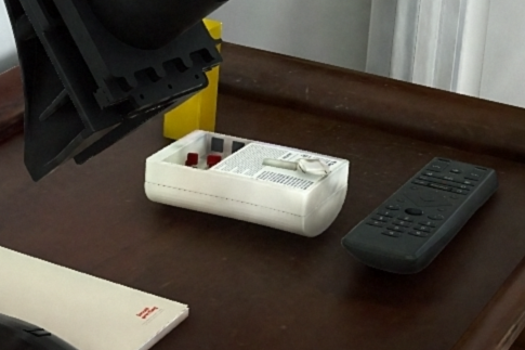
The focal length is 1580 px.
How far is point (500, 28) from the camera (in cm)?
224.5
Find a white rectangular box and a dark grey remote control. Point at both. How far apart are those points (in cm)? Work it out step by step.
White rectangular box: pixel (310, 205), depth ≈ 92.7 cm
Dark grey remote control: pixel (457, 185), depth ≈ 99.6 cm
Difference in the image plane ≈ 9.4 cm
Depth difference = 99.6 − 92.7 = 6.9 cm
Total distance = √(difference in the image plane² + depth difference²) = √(9.4² + 6.9²) = 11.7 cm
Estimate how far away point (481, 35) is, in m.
2.238
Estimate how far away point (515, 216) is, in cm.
101.0
